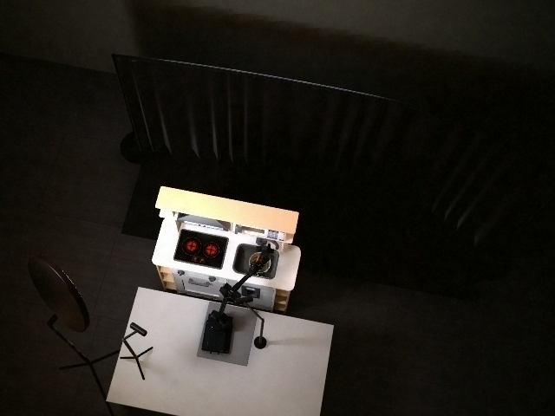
For the log: distance between the microwave door at column 249, row 229 and point column 512, row 250, in m?
about 1.97 m
From the camera, how far is the microwave door at column 249, row 229, in m?
about 3.51 m
How far does the camera sit from point column 503, row 130, in m?
about 4.62 m
Point column 114, row 383 is how far from the camera, in m?
about 3.58 m
Tell me how far into the scene point column 38, row 331 sits, measured from the camera. (in m)
about 4.10 m
how far behind point column 55, row 268, depth-wise, is point column 512, row 250, in m?
about 1.90 m
Can you measure point column 398, row 414 to point column 55, row 268, in m?
about 2.35 m
What's the camera depth reading for point column 336, row 171, in m?
about 4.51 m
